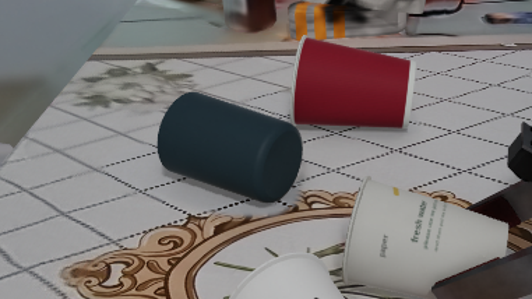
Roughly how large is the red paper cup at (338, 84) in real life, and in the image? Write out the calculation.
Actual size ≈ 10.7 cm
Endpoints: (292, 79), (413, 94)
Size in the image = √((413 - 292)² + (94 - 79)²) = 122 px
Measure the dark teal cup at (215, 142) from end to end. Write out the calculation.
Actual size ≈ 11.8 cm
Endpoints: (160, 124), (298, 170)
Size in the image = √((298 - 160)² + (170 - 124)²) = 145 px
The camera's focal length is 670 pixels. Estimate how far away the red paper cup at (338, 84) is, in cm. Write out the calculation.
Distance from the camera = focal length × actual size / size in the image = 670 × 10.7 / 122 = 58.8 cm
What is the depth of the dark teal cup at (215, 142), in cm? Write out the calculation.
Distance from the camera = focal length × actual size / size in the image = 670 × 11.8 / 145 = 54.5 cm
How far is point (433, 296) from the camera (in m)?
0.393
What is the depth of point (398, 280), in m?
0.393
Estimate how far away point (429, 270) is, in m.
0.384
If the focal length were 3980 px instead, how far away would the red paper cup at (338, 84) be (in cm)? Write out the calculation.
Distance from the camera = focal length × actual size / size in the image = 3980 × 10.7 / 122 = 349.1 cm
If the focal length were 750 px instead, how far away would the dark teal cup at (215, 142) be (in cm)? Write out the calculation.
Distance from the camera = focal length × actual size / size in the image = 750 × 11.8 / 145 = 61.0 cm
